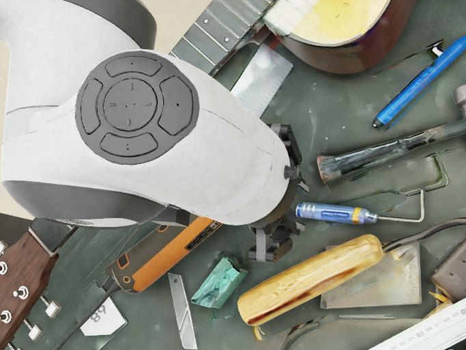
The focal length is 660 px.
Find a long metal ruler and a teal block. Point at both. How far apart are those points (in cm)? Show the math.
Long metal ruler: at (437, 326), depth ~ 65.2 cm
Teal block: at (212, 287), depth ~ 71.6 cm
Offset across the image ~ 23.6 cm
Depth offset = 71.6 - 65.2 = 6.4 cm
Straight-line distance = sqrt(offset across the image**2 + depth offset**2) = sqrt(23.6**2 + 6.4**2) = 24.5 cm
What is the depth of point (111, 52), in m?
0.448
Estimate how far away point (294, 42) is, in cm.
66.9
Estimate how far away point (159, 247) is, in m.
0.725
